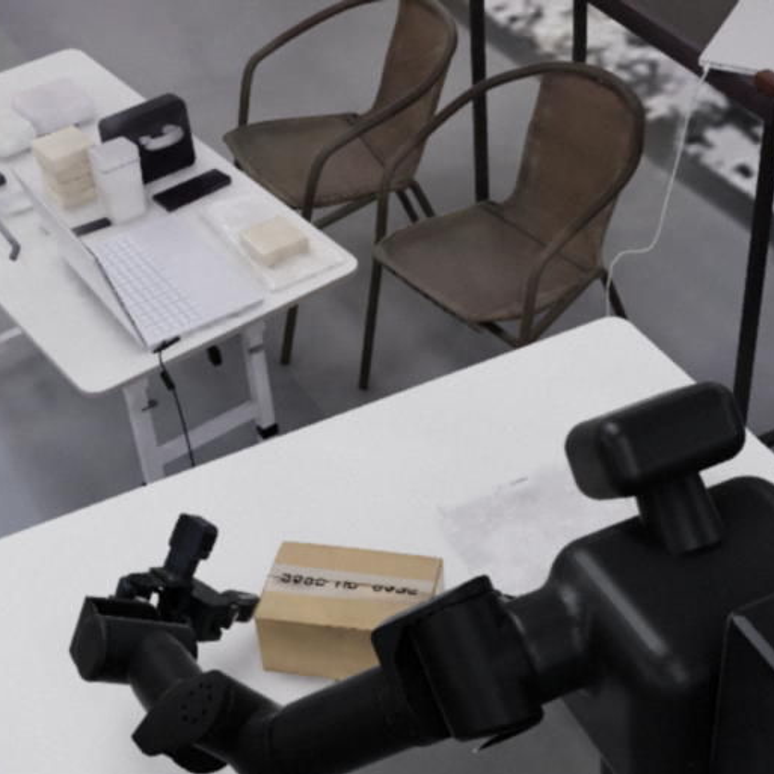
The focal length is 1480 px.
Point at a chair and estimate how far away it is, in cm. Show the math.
Position in the image: (587, 141)
Edges: (376, 216), (603, 239)
Apparent size = sqrt((603 - 376)^2 + (239 - 216)^2) = 228 px
Physical size: about 52.3 cm
Depth = focal length * physical size / apparent size = 1480 * 52.3 / 228 = 339.5 cm
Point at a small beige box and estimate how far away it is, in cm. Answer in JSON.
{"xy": [255, 239], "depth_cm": 285.5}
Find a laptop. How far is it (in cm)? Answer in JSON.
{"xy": [193, 294], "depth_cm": 278.0}
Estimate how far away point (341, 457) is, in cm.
228.2
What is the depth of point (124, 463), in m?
3.476
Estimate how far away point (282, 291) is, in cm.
280.1
